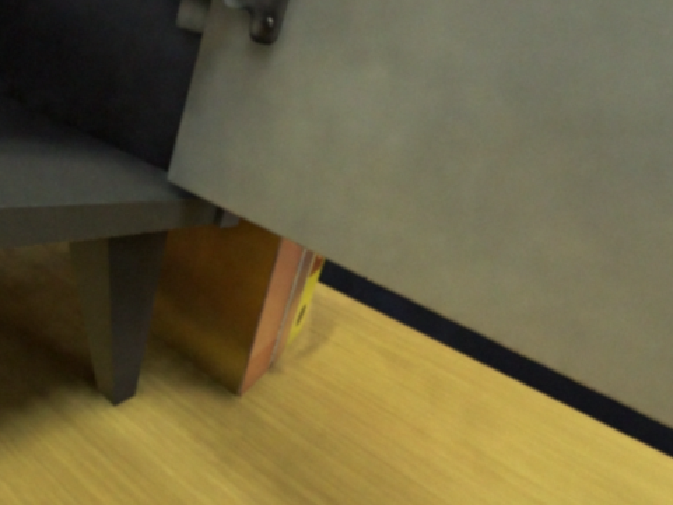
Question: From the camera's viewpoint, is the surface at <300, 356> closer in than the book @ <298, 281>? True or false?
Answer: False

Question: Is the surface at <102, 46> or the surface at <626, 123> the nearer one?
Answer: surface at <626, 123>

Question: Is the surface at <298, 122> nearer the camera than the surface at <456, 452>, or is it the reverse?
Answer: surface at <298, 122>

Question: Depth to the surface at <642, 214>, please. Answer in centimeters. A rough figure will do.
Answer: 13

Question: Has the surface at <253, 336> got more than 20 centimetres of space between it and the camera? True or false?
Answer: True

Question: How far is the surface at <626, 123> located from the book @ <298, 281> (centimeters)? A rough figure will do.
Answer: 22

